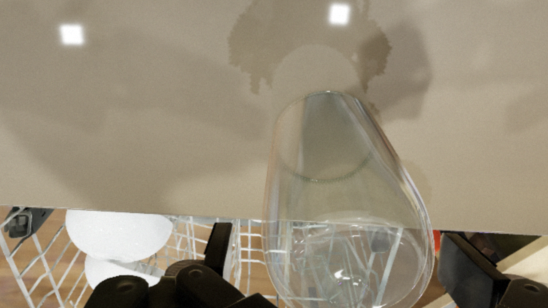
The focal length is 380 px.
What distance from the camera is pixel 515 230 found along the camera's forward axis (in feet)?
0.902

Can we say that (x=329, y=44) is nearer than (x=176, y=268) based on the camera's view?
No

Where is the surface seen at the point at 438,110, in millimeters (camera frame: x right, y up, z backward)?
(100, 27, -229)

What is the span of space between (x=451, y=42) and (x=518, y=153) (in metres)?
0.092

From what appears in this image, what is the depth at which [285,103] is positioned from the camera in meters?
0.229

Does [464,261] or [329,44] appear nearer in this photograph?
[464,261]

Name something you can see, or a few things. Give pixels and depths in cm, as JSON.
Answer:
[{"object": "tumbler", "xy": [323, 207], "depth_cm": 13.3}]

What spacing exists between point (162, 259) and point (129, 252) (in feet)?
3.471

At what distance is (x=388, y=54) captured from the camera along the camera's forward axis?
0.698ft

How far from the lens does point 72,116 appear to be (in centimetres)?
23.6

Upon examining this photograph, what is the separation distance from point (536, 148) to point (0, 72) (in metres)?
0.332

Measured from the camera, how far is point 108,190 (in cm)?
26.5

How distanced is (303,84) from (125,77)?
0.105 m

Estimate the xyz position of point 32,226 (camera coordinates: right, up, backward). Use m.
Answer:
(-0.335, -0.100, -0.524)

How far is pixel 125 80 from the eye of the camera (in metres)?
0.224

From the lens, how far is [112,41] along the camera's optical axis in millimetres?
213

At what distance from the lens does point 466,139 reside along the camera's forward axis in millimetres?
238

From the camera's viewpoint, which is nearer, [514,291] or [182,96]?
[514,291]
